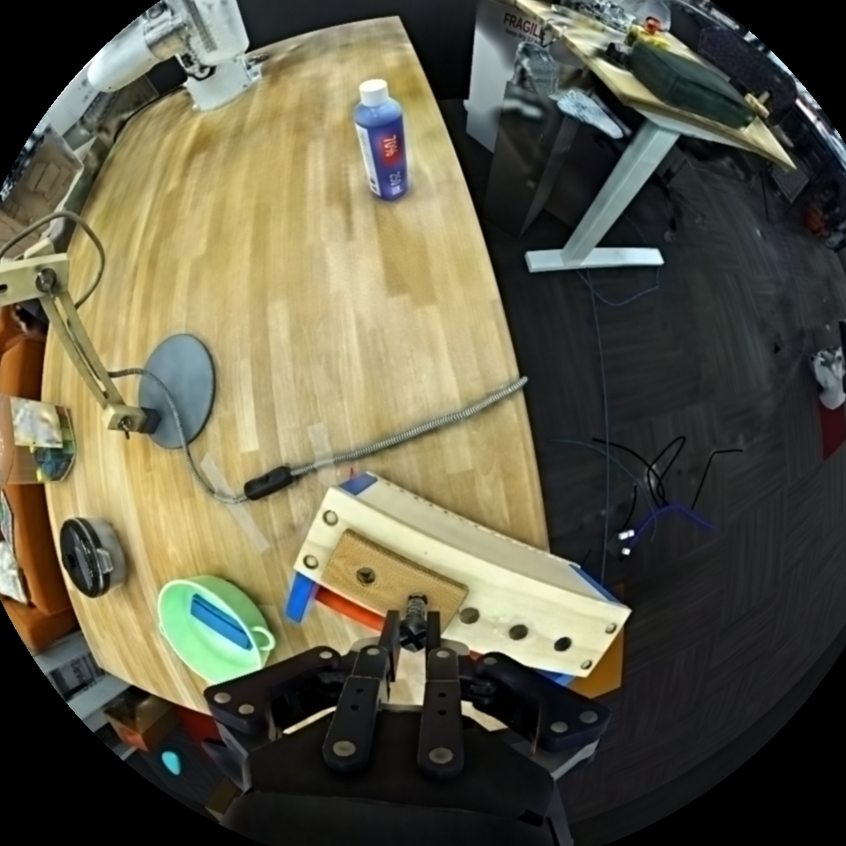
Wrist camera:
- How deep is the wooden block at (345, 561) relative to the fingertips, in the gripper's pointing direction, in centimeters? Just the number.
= 3.9
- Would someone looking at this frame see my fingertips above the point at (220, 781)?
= yes
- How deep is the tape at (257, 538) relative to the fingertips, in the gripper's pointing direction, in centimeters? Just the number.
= 16.9
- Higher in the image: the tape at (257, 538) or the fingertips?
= the tape at (257, 538)
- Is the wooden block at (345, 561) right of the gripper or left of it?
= left
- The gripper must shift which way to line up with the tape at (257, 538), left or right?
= left
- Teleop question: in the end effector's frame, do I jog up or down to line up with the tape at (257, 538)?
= down
